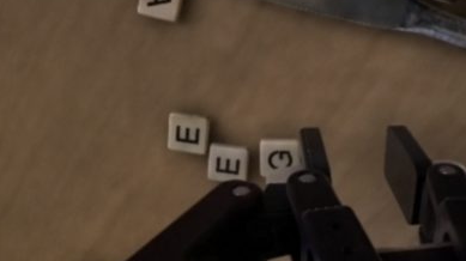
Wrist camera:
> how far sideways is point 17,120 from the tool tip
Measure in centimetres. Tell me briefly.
About 16.8 cm to the left, I think.
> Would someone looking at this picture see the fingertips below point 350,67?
Yes.
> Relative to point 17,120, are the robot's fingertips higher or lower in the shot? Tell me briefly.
In the shot, the robot's fingertips appear lower than point 17,120.
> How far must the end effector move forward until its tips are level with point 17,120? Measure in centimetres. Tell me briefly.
Still 4.7 cm.
